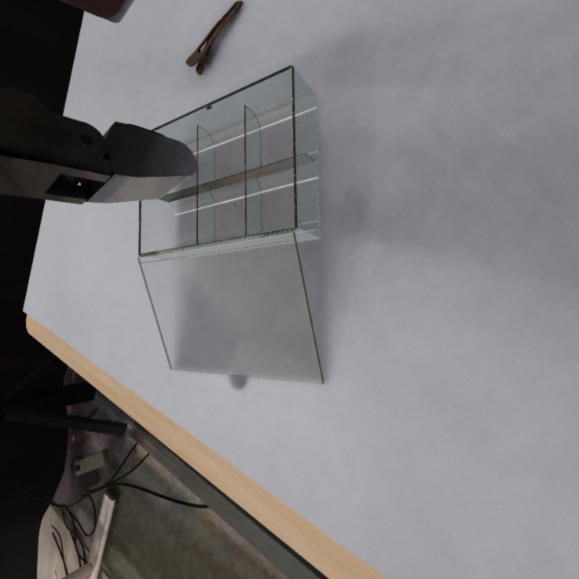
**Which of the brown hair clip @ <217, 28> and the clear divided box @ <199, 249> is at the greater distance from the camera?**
the brown hair clip

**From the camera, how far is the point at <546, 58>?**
about 8.3 inches

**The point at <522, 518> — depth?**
about 8.0 inches

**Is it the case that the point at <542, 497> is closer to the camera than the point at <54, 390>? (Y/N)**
Y

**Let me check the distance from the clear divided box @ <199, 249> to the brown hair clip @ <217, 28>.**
about 9.3 inches

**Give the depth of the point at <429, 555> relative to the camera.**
about 9.0 inches

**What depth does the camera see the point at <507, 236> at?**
about 8.5 inches

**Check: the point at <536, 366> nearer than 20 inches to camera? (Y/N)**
Y

